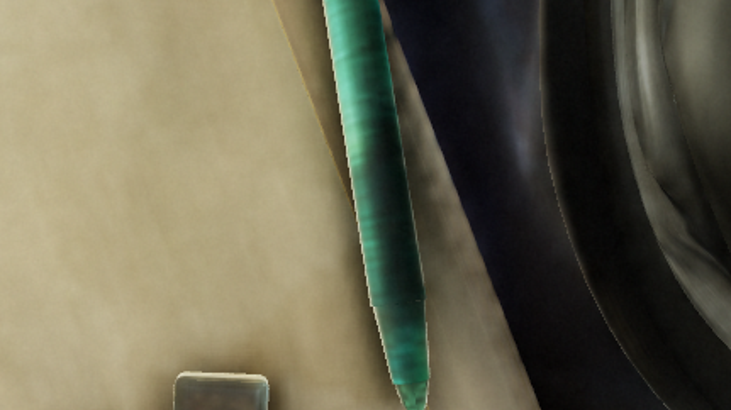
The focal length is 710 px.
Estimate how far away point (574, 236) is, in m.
0.117
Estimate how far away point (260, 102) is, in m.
0.154
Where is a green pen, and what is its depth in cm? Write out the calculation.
Position in the image: (382, 171)
Endpoints: (346, 150), (401, 142)
Apparent span = √((401 − 346)² + (150 − 142)²) = 56 px
Actual span ≈ 1.1 cm
Depth = focal length × actual span / apparent span = 710 × 1.1 / 56 = 13.9 cm
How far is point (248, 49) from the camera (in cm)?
15.4
